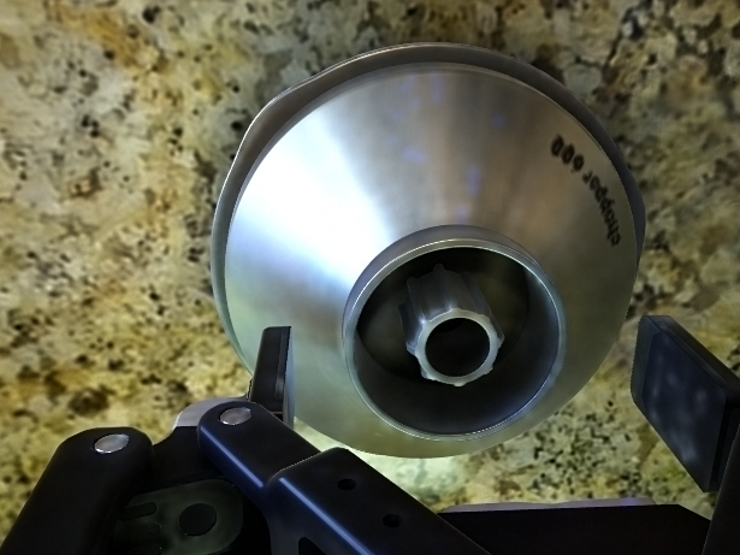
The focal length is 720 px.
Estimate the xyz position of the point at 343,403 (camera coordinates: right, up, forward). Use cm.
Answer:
(-0.8, -3.7, 20.9)

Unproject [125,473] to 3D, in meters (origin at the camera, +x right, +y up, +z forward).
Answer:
(-0.034, -0.028, 0.102)

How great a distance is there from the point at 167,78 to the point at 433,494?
0.189 meters

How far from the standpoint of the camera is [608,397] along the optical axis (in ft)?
0.937

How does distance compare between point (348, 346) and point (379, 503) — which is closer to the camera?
point (379, 503)

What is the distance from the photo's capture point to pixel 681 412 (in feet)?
0.472

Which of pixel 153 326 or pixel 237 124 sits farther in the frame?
pixel 153 326

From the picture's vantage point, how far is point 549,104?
20.2cm

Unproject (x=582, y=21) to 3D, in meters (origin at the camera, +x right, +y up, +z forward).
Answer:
(0.069, 0.083, 0.236)

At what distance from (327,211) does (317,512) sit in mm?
113

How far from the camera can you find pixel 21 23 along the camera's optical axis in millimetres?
227

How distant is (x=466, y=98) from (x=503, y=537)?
13.2 cm

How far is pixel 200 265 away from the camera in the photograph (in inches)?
10.16

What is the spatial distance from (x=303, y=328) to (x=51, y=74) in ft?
0.397

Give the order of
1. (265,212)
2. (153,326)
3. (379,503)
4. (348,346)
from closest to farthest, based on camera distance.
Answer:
(379,503) → (348,346) → (265,212) → (153,326)

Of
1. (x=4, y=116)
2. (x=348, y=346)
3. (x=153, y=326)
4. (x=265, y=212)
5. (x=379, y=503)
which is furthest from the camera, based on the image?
(x=153, y=326)

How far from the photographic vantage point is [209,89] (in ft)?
0.779

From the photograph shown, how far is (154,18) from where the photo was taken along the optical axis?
229 mm

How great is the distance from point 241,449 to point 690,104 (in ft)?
0.684

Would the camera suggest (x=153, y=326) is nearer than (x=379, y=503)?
No

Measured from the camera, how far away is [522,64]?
0.212 m

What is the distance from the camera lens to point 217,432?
0.362ft
